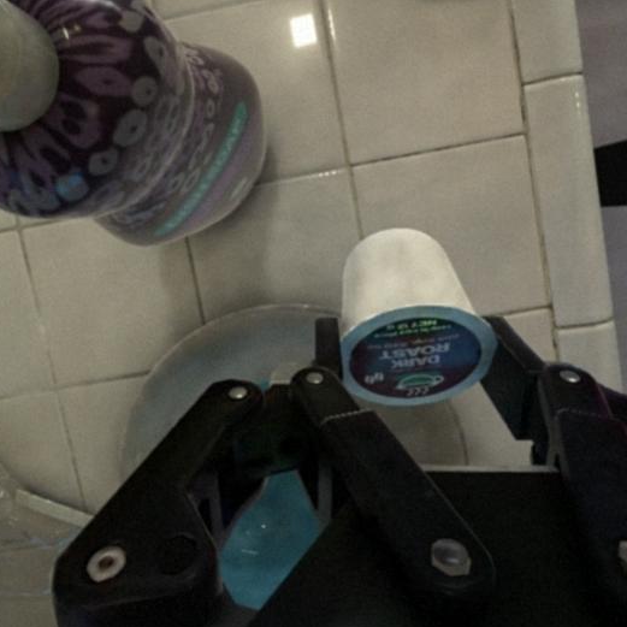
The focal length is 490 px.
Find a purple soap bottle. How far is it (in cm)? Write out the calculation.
Pixel: (123, 106)
Endpoints: (58, 218), (150, 6)
Size in pixels = √((150 - 58)² + (218 - 6)²) = 231 px
Actual size ≈ 5.7 cm
Distance from the camera = focal length × actual size / size in pixels = 490 × 5.7 / 231 = 12.1 cm
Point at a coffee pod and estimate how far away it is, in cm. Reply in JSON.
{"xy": [394, 342], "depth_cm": 14.3}
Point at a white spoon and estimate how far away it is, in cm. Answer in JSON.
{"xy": [80, 521], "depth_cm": 33.3}
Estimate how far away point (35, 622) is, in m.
0.36
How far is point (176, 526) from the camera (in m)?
0.08
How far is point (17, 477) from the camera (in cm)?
34.8
